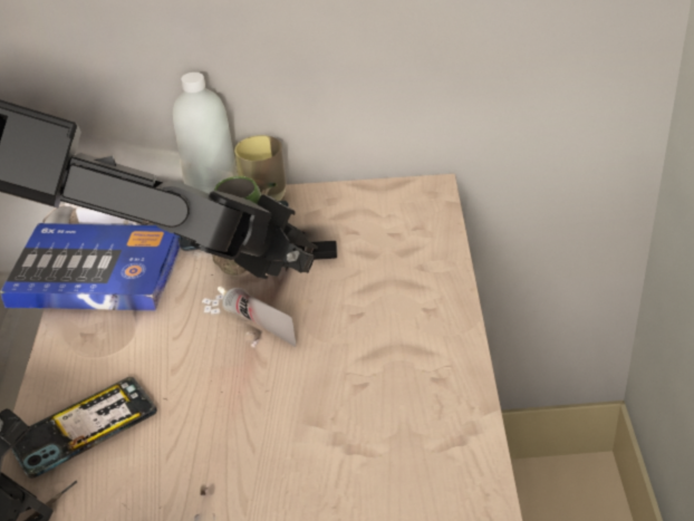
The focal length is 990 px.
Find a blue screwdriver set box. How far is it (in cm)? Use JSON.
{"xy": [49, 271], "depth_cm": 138.7}
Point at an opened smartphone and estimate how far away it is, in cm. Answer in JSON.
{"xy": [57, 445], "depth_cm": 117.4}
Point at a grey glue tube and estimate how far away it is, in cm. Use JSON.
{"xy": [285, 331], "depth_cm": 129.4}
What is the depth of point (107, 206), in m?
1.211
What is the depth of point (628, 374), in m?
1.948
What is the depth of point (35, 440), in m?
1.182
